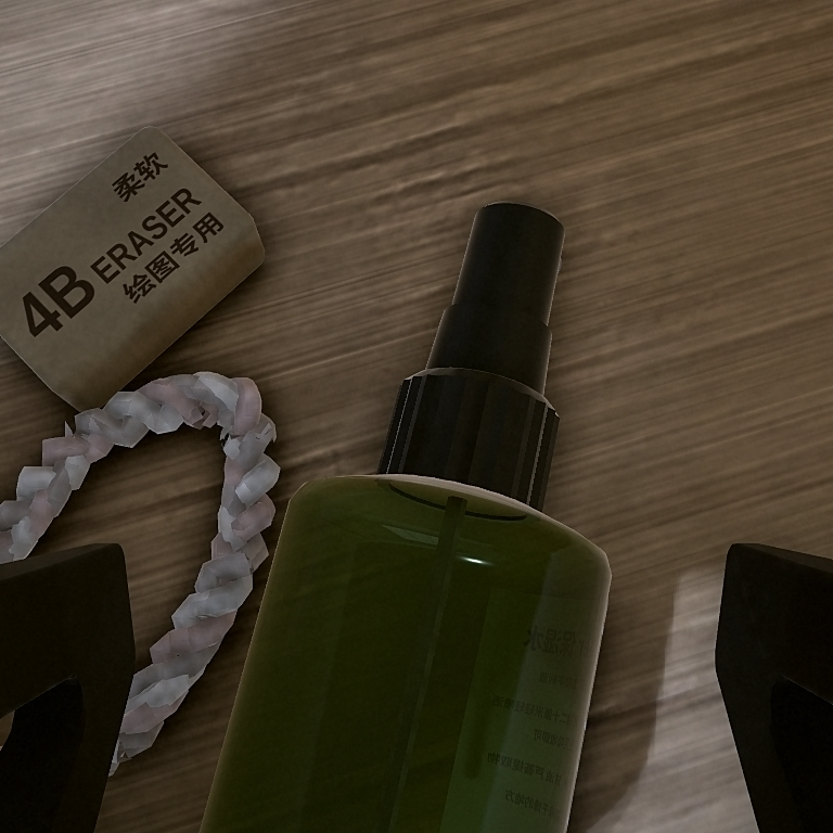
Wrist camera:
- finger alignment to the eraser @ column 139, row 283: 41 mm to the left, 20 mm up
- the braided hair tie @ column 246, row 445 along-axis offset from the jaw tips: 47 mm
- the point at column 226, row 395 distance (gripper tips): 59 mm
